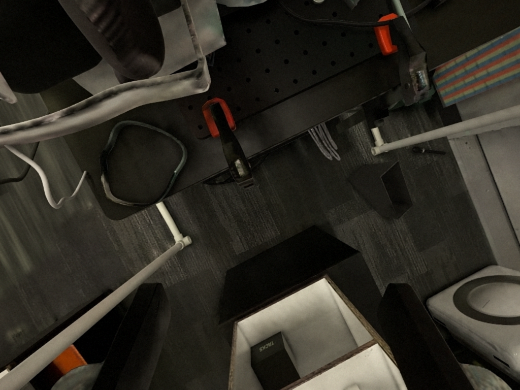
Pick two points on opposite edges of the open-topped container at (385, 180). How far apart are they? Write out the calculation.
True size ~ 26.7 cm
Edge pixels: (368, 164), (408, 210)
Size in the image = sqrt((408 - 368)**2 + (210 - 164)**2) = 61 px
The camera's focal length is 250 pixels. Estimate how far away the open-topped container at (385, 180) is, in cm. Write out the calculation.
Distance from the camera = focal length * true size / size in the image = 250 * 26.7 / 61 = 109.4 cm
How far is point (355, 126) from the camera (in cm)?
121.8
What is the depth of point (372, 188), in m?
1.061
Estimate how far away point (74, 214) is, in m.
1.167
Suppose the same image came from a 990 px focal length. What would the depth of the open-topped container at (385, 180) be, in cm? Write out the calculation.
Distance from the camera = focal length * true size / size in the image = 990 * 26.7 / 61 = 433.3 cm
